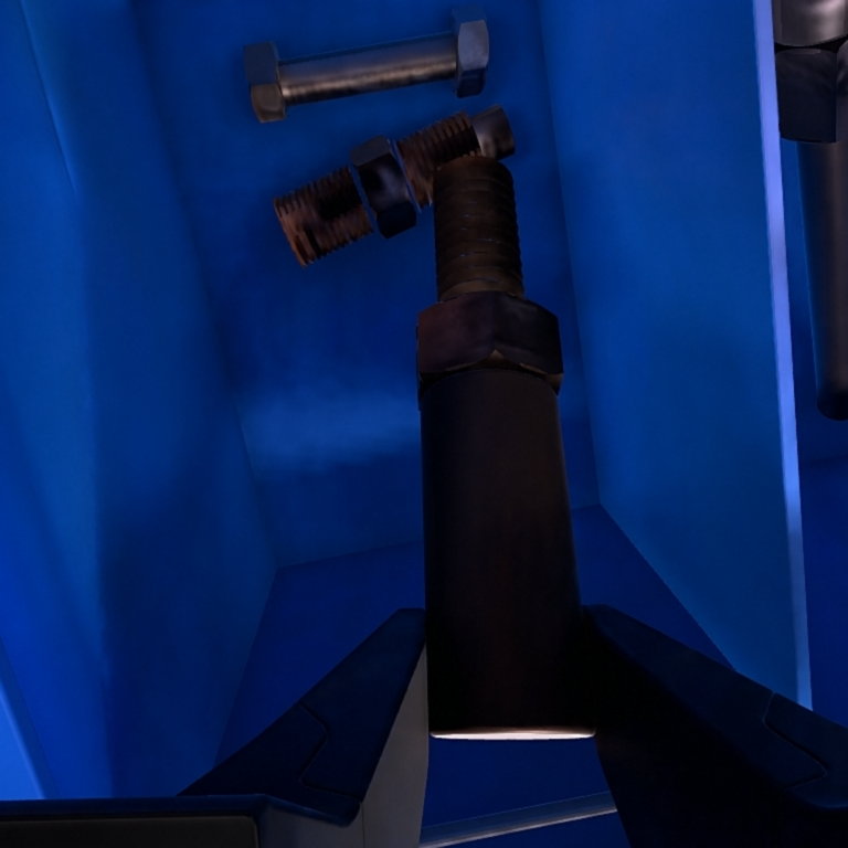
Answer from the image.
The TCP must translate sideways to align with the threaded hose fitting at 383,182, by 2cm left.
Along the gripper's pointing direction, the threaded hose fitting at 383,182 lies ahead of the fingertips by 9cm.
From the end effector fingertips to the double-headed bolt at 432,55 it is 14cm.
